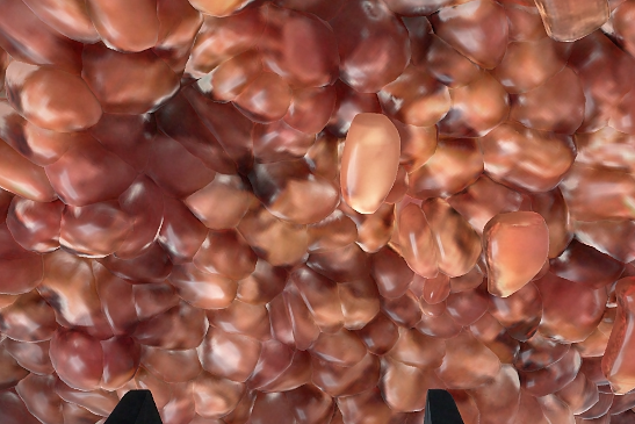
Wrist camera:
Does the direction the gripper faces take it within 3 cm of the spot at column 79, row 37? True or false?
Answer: False
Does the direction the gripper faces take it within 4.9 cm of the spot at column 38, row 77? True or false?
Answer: False
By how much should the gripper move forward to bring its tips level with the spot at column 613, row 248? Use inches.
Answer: 4.6 in
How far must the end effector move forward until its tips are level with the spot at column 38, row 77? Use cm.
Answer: 11.4 cm
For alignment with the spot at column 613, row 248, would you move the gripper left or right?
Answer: Right
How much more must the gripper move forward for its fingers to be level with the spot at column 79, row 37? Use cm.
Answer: 12.2 cm
